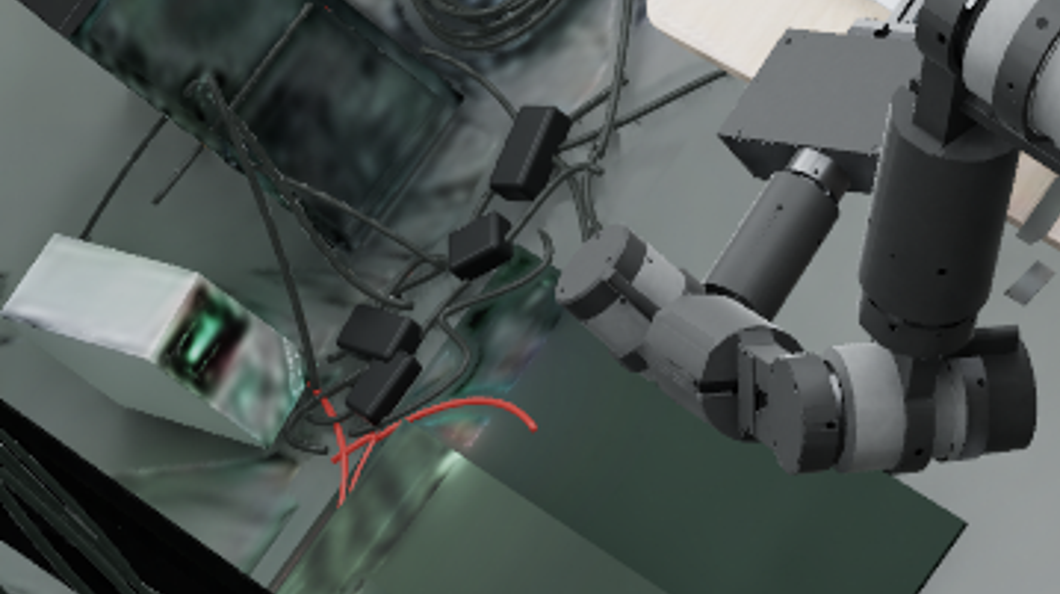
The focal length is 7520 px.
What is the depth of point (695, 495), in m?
5.524
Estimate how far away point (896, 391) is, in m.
4.100
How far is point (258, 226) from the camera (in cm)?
599.7
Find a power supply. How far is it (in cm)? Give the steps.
Position in the image: (146, 341)
Edge pixels: (38, 258), (284, 422)
Span in pixels = sqrt((284 - 38)**2 + (422 - 258)**2) = 296 px
Real span ~ 23.7 cm
Distance from the camera = focal length * real span / span in pixels = 7520 * 23.7 / 296 = 602.1 cm
